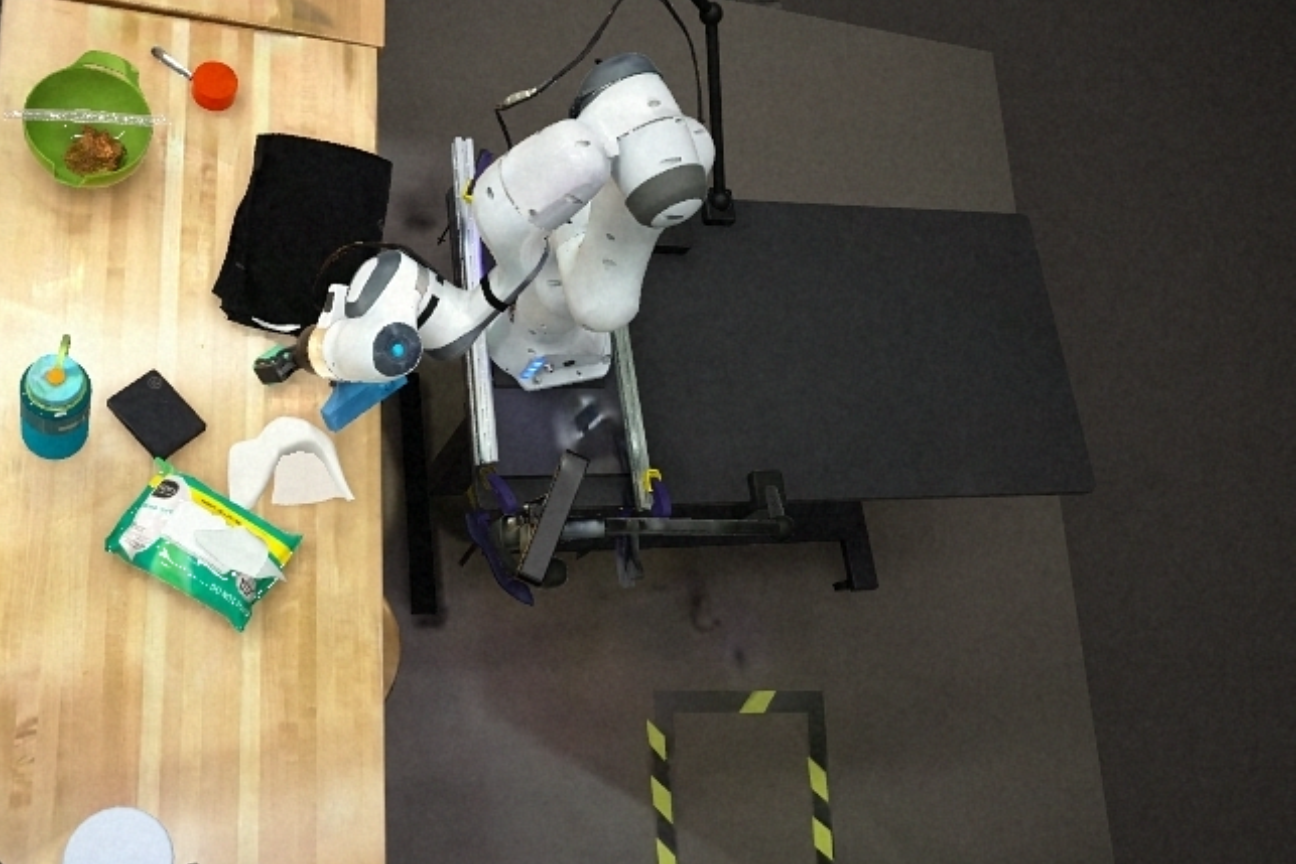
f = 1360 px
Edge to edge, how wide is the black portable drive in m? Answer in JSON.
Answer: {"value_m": 0.12}
